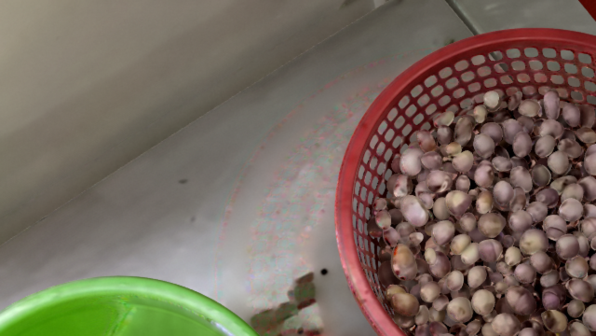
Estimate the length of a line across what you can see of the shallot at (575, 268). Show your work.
Physical span ≈ 2.1 cm
Endpoints: (566, 272), (587, 263)
Span in the image = sqrt((587 - 566)^2 + (272 - 263)^2) = 23 px
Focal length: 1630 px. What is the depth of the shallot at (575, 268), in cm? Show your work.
Distance = focal length * physical span / span in the image = 1630 * 2.1 / 23 = 148.8 cm
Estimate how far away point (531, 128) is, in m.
1.62
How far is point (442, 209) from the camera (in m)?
1.55
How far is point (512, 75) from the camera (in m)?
1.63
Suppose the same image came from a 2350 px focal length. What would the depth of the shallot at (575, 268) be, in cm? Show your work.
Distance = focal length * physical span / span in the image = 2350 * 2.1 / 23 = 214.6 cm
